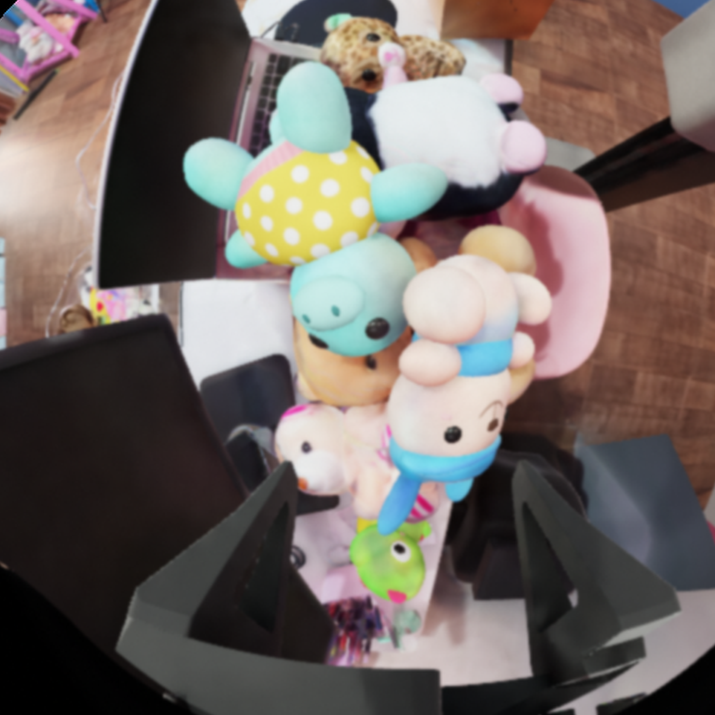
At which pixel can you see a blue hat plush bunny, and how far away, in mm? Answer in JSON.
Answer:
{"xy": [437, 401], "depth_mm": 225}

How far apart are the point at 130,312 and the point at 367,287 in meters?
1.16

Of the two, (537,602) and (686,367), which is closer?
(537,602)

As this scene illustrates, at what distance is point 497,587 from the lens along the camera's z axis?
745 mm

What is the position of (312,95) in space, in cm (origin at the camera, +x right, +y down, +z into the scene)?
(-2.9, -14.2, 16.6)

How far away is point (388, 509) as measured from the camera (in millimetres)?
283

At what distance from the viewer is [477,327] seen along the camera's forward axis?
196mm

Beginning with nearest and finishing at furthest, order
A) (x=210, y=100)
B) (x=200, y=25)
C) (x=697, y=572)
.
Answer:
(x=200, y=25)
(x=210, y=100)
(x=697, y=572)

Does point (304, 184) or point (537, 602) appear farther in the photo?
point (304, 184)

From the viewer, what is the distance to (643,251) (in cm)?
110.5

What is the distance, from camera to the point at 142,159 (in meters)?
0.21

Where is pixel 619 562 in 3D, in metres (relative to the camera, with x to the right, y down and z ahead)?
(0.062, 0.050, 0.063)

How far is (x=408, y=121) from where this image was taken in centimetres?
24.4

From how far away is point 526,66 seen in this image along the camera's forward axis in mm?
1021

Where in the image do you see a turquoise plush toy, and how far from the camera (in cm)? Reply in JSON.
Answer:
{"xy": [339, 187], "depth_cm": 20.1}

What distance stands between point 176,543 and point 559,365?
0.51 meters

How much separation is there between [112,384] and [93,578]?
153mm

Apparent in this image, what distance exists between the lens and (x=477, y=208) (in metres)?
0.28

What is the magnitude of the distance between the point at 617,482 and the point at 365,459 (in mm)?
1315
